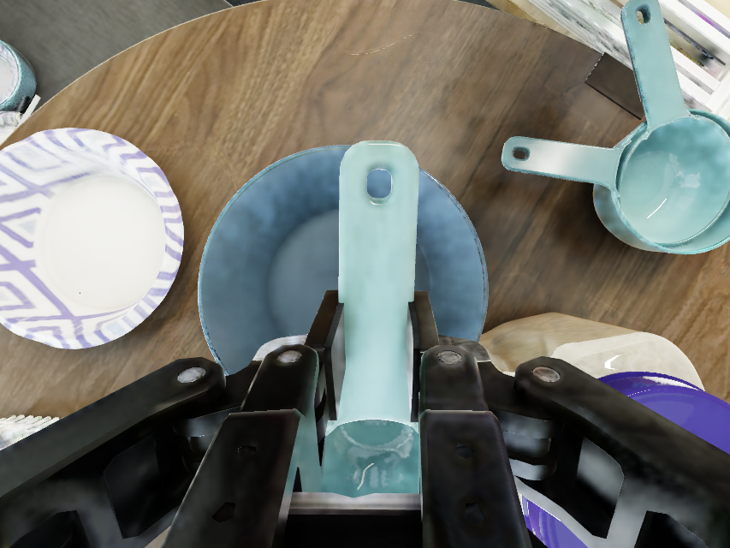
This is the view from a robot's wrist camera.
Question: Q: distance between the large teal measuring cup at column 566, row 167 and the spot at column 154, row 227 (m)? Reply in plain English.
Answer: The direct distance between the large teal measuring cup at column 566, row 167 and the spot at column 154, row 227 works out to 0.300 meters.

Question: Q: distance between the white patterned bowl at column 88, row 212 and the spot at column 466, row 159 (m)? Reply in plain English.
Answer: The direct distance between the white patterned bowl at column 88, row 212 and the spot at column 466, row 159 works out to 0.294 meters.

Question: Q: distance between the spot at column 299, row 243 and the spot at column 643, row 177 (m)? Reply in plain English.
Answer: The direct distance between the spot at column 299, row 243 and the spot at column 643, row 177 works out to 0.258 meters.

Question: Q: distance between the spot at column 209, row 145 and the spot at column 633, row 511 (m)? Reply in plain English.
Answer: The direct distance between the spot at column 209, row 145 and the spot at column 633, row 511 works out to 0.326 meters.

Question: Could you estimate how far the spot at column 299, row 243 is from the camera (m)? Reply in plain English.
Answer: The spot at column 299, row 243 has a depth from the camera of 0.299 meters.

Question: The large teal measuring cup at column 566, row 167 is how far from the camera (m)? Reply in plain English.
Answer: The large teal measuring cup at column 566, row 167 is at a depth of 0.236 meters.

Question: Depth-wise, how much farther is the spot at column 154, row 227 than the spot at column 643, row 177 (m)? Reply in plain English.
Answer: The additional distance from the camera to the spot at column 154, row 227, beyond the spot at column 643, row 177, is 0.044 meters.

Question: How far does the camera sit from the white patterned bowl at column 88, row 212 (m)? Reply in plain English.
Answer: In camera coordinates, the white patterned bowl at column 88, row 212 has a depth of 0.313 meters.

